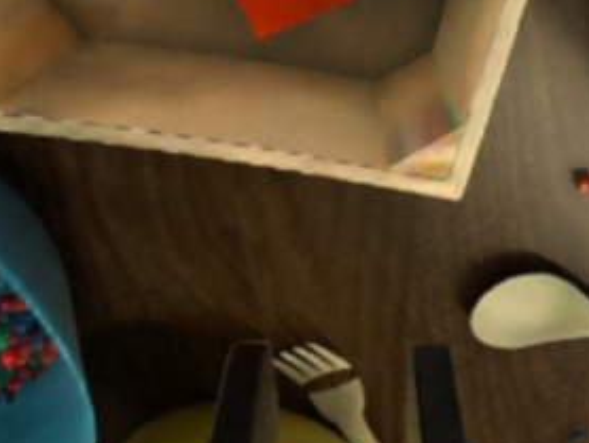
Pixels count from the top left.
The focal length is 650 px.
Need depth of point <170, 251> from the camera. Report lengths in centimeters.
Approx. 24.1 centimeters.

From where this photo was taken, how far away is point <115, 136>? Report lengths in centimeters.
Approx. 14.8 centimeters.

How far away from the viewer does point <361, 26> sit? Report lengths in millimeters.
Approx. 188 millimeters.

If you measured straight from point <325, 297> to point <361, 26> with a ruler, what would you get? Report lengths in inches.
Approx. 4.2 inches.

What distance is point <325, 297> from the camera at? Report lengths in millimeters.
Approx. 249 millimeters.

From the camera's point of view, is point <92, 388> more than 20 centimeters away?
Yes.

